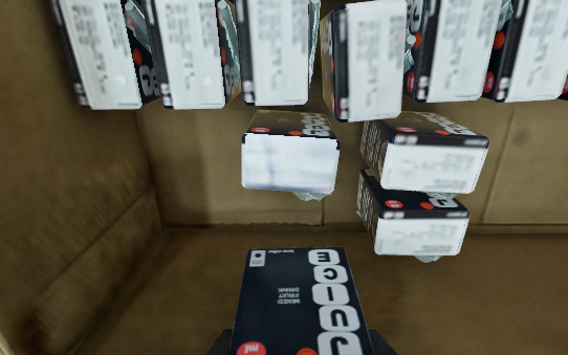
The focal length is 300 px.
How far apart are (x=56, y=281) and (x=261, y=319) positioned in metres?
0.097

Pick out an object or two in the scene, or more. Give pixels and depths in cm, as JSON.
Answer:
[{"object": "juice carton", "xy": [305, 315], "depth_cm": 10.6}]

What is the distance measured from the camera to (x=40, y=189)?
0.406 feet

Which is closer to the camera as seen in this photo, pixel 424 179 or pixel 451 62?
pixel 451 62

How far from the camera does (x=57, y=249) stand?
0.132 metres

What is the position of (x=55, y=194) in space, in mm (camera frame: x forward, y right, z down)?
(131, -101, 8)

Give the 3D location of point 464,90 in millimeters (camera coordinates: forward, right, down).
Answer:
(135, 83, -40)

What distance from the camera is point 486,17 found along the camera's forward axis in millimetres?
124

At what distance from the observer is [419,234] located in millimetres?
167

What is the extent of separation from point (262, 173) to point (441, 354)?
0.125 m

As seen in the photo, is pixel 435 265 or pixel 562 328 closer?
pixel 562 328

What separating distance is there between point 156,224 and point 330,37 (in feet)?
0.611

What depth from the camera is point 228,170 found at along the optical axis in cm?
22.0

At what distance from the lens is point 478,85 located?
0.134 m

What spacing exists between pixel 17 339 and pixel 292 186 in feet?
0.423

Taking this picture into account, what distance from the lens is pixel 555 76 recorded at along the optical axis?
0.132m

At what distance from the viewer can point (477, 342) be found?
14.7cm
